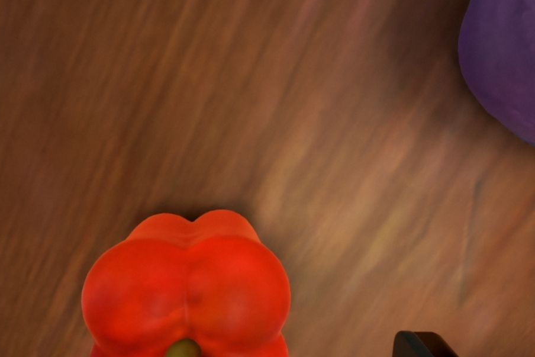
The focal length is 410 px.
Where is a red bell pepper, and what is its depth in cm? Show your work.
Position in the image: (208, 340)
Opposite edges: (91, 334), (286, 316)
Size in the image = √((286 − 91)² + (334 − 316)²) = 196 px
True size ≈ 3.9 cm
Depth = focal length × true size / size in the image = 410 × 3.9 / 196 = 8.2 cm
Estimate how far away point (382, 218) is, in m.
0.134
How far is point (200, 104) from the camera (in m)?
0.125
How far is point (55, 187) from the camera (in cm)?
13.1
